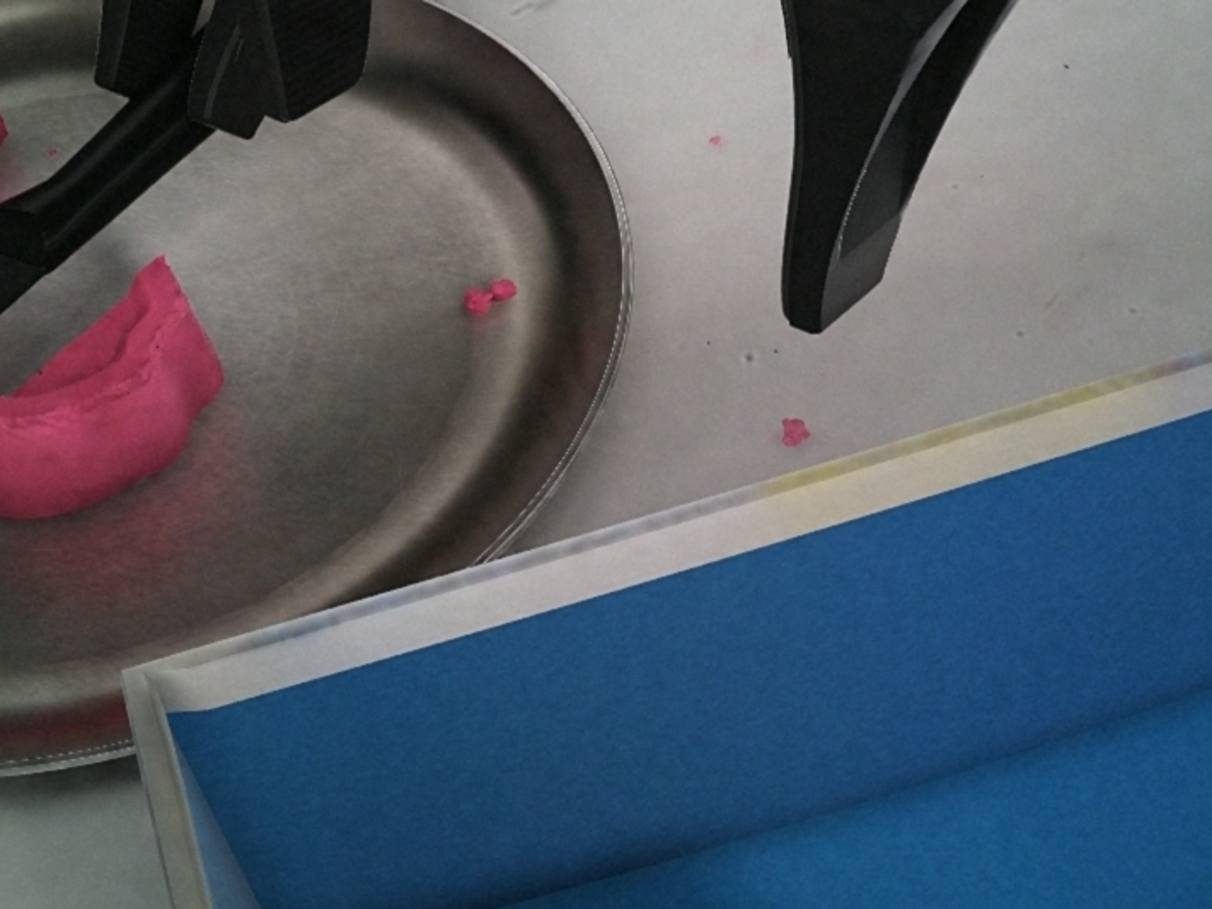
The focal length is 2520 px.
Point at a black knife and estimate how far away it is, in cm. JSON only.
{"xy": [36, 224], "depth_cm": 54.7}
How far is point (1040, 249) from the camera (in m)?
0.58
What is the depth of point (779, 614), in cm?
43.2
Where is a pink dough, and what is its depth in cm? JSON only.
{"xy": [104, 425], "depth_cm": 53.2}
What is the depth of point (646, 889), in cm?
46.8
